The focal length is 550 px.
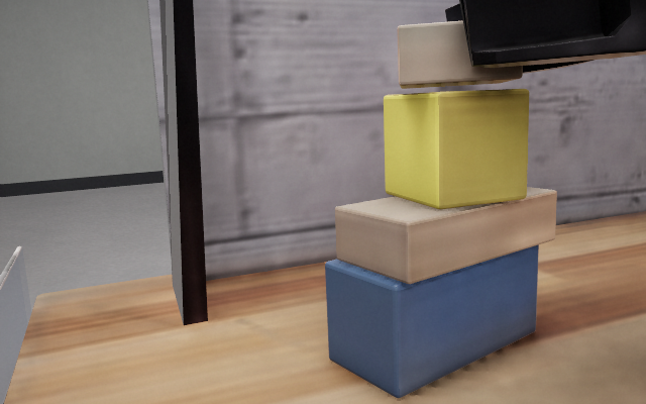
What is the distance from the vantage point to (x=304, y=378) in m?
0.146

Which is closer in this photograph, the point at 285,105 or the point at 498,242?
the point at 498,242

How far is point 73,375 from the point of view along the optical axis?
0.501 feet

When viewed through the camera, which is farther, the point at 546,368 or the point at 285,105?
the point at 285,105

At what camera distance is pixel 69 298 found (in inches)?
8.49

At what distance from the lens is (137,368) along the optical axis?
6.11 inches

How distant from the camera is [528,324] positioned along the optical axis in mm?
164

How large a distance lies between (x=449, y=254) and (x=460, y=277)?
11 mm

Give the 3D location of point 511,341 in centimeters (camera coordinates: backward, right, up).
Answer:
(-15.9, 5.5, -4.1)

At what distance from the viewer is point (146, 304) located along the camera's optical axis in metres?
0.205

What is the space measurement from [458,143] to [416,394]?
0.063 metres

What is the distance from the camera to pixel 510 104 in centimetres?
13.7

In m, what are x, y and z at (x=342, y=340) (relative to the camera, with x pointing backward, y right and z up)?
(-0.147, 0.005, -0.037)

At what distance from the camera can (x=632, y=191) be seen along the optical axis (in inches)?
12.54

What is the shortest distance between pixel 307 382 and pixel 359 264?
3.4 centimetres

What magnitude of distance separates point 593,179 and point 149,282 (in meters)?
0.241

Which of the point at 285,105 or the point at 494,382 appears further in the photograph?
the point at 285,105
